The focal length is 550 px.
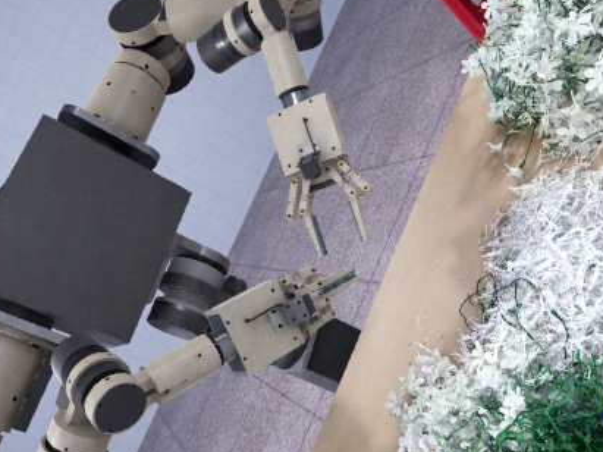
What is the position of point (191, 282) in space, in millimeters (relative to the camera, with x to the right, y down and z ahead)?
(-197, 103, 969)

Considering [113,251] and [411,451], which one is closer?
[411,451]

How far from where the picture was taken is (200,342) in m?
0.566

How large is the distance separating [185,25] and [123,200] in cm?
32.8

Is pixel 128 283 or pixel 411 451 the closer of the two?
pixel 411 451

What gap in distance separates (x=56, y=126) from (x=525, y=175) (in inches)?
27.49

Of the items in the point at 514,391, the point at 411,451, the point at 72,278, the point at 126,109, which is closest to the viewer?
the point at 514,391

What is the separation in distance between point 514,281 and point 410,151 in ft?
6.791

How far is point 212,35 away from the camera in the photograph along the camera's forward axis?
2.501 ft

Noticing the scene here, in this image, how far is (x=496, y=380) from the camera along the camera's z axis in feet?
1.756

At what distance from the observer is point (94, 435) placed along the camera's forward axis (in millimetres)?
537

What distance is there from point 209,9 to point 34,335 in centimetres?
60.2

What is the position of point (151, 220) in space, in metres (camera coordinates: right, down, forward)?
(-0.254, -0.006, 0.928)

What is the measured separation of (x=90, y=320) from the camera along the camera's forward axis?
837mm

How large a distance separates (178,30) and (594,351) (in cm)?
83.7

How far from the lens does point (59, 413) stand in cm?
55.4

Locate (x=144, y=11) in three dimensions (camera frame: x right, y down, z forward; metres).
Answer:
(-0.287, -0.385, 1.031)

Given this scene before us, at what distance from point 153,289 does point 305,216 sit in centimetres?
35.6

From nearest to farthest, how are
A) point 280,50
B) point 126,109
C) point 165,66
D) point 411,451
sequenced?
point 411,451
point 280,50
point 126,109
point 165,66

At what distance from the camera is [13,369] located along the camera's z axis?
795 mm

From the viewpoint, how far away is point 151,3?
3.403ft

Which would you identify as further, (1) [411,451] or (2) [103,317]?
(2) [103,317]

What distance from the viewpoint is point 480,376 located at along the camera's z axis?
55.4 centimetres
